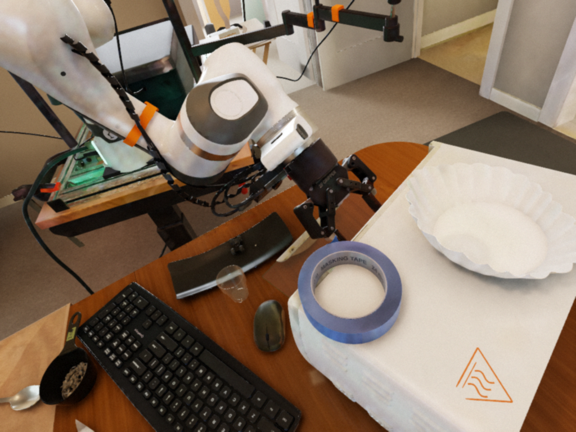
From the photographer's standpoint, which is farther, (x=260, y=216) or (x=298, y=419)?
(x=260, y=216)

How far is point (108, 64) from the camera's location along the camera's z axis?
101.2 cm

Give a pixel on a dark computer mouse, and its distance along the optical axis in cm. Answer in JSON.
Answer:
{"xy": [266, 321], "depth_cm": 55.2}

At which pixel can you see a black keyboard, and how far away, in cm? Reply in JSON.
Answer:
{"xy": [210, 398], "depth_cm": 49.2}

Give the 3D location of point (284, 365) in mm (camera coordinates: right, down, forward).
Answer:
(-6, 238, 522)

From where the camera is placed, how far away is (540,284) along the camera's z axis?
323mm

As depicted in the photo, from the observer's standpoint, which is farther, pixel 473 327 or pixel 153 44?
pixel 153 44

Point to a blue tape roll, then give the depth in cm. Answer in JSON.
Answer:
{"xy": [348, 329], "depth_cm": 30.8}

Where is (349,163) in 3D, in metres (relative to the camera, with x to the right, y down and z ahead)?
(0.100, -0.084, 0.531)

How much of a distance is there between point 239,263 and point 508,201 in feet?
1.578

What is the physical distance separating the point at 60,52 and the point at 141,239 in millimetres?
1766

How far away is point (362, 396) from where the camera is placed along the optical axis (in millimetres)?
368

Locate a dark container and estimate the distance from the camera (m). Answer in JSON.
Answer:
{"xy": [65, 387], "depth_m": 0.555}

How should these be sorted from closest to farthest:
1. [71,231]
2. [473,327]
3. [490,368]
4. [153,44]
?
[490,368] < [473,327] < [71,231] < [153,44]

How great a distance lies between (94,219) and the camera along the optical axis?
0.921 metres

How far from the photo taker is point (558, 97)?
1.796 metres

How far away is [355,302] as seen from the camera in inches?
13.86

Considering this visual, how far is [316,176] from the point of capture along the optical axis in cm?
48.5

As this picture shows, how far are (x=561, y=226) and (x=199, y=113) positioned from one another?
0.414 metres

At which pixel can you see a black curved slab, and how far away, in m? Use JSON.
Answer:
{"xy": [253, 242], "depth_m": 0.708}

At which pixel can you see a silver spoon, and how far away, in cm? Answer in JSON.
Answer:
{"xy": [20, 403], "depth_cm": 56.9}

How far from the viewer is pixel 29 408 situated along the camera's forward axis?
1.845ft

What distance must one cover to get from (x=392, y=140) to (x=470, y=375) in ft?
6.660
